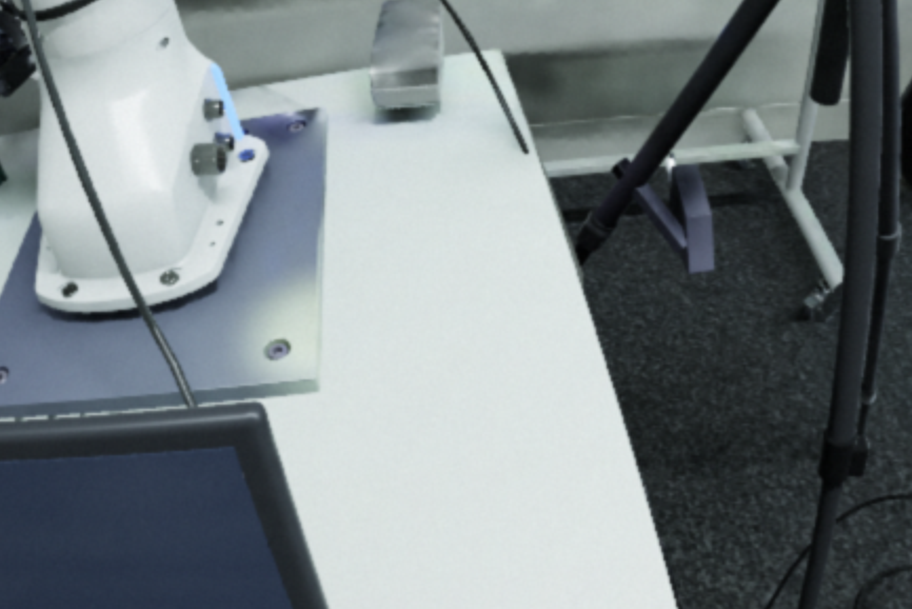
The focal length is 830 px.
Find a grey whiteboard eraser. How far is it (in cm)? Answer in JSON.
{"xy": [413, 49], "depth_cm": 68.7}
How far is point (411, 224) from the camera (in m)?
0.603
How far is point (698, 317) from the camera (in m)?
1.429
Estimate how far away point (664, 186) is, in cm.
171.3
